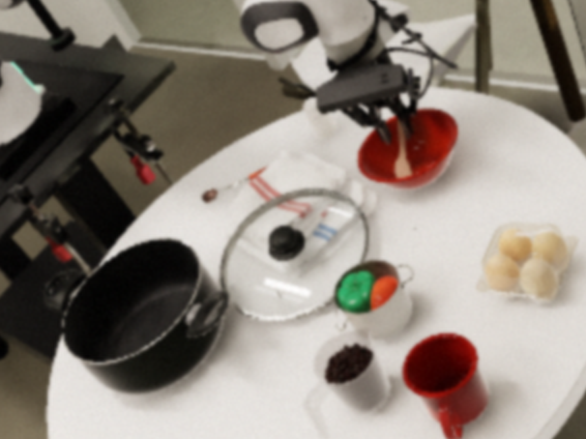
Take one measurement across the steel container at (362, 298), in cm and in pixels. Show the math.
Physical size ≈ 10.6 cm
Opposite edges: (333, 297), (411, 302)
Size in pixels = sqrt((411 - 333)^2 + (302 - 297)^2) = 78 px
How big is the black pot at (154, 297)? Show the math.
Physical size ≈ 25.2 cm
Opposite edges: (69, 351), (215, 282)
Size in pixels = sqrt((215 - 69)^2 + (351 - 282)^2) = 161 px
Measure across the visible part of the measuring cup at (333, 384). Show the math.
Physical size ≈ 11.0 cm
Opposite edges: (302, 404), (378, 358)
Size in pixels = sqrt((378 - 302)^2 + (404 - 358)^2) = 89 px
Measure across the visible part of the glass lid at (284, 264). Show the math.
Physical size ≈ 24.7 cm
Opposite edges: (238, 311), (350, 199)
Size in pixels = sqrt((350 - 238)^2 + (311 - 199)^2) = 158 px
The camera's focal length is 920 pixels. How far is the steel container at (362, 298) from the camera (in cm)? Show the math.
Distance from the camera = focal length * physical size / size in pixels = 920 * 10.6 / 78 = 125.0 cm
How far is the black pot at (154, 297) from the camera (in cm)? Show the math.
Distance from the camera = focal length * physical size / size in pixels = 920 * 25.2 / 161 = 144.0 cm
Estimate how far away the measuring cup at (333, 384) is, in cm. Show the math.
Distance from the camera = focal length * physical size / size in pixels = 920 * 11.0 / 89 = 113.7 cm
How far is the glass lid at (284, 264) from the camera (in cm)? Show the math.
Distance from the camera = focal length * physical size / size in pixels = 920 * 24.7 / 158 = 143.8 cm
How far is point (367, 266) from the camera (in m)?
1.277
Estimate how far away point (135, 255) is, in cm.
149.8
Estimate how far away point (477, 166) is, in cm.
139.9
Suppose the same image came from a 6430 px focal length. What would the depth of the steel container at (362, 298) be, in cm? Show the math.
Distance from the camera = focal length * physical size / size in pixels = 6430 * 10.6 / 78 = 873.8 cm
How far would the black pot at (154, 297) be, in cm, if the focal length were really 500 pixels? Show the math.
Distance from the camera = focal length * physical size / size in pixels = 500 * 25.2 / 161 = 78.3 cm
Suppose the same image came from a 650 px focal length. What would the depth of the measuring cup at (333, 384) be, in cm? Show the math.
Distance from the camera = focal length * physical size / size in pixels = 650 * 11.0 / 89 = 80.3 cm
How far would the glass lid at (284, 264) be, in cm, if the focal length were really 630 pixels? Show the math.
Distance from the camera = focal length * physical size / size in pixels = 630 * 24.7 / 158 = 98.5 cm
